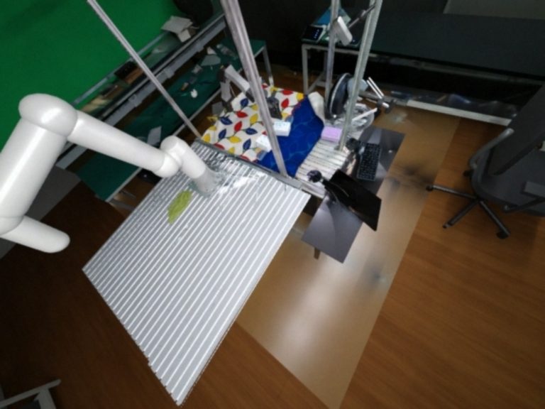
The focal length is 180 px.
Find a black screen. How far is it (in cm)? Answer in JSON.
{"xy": [372, 205], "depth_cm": 100.0}
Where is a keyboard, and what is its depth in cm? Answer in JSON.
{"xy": [370, 157], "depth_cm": 112.8}
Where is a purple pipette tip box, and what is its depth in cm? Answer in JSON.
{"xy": [328, 132], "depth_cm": 120.8}
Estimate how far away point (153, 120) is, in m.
1.82
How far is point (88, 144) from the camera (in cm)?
60.9
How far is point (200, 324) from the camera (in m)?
0.88
